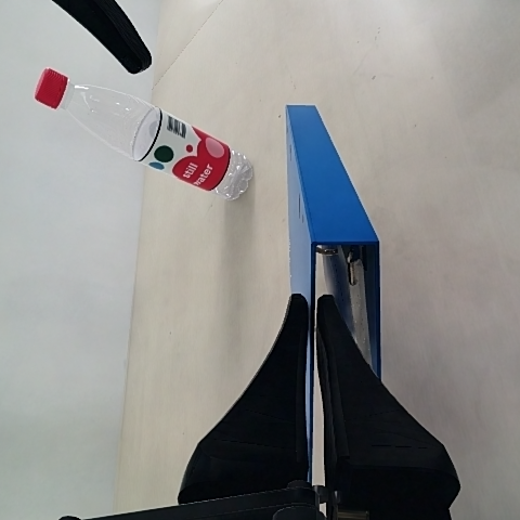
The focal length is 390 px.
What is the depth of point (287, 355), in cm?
10.6
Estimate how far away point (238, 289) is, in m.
0.458
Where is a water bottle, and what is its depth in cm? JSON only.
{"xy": [99, 105], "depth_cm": 37.3}
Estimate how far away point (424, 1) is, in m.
0.367
